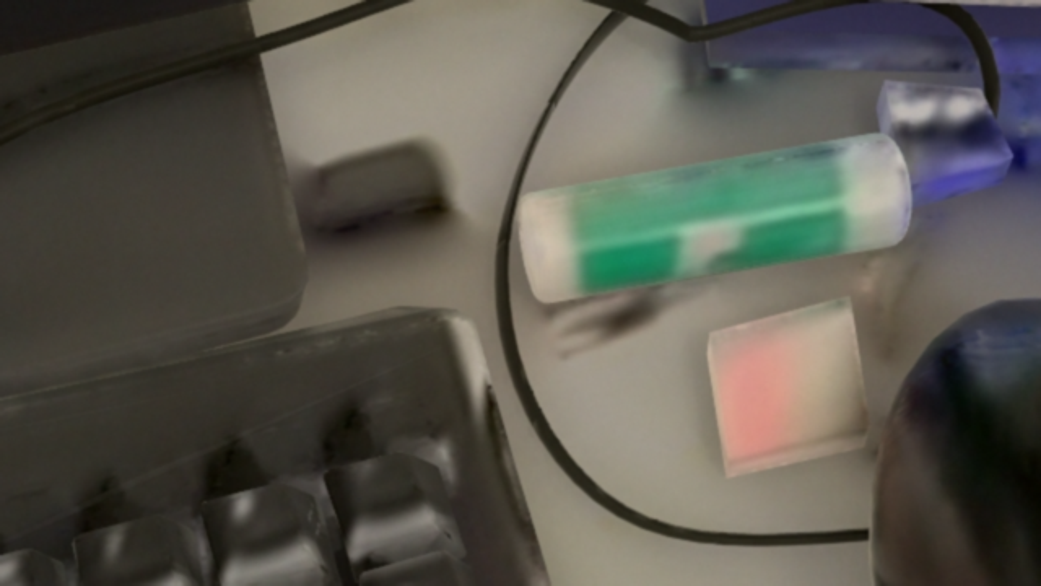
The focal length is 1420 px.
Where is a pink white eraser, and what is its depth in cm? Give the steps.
Location: (809, 397)
Edge pixels: (714, 403), (862, 370)
Apparent span = √((862 - 714)² + (403 - 370)²) = 152 px
Real span ≈ 2.6 cm
Depth = focal length × real span / apparent span = 1420 × 2.6 / 152 = 24.3 cm
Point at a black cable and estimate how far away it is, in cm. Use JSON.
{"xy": [749, 539], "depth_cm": 22.6}
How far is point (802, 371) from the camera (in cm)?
24.2
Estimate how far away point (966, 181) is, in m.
0.272
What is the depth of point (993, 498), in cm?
19.9
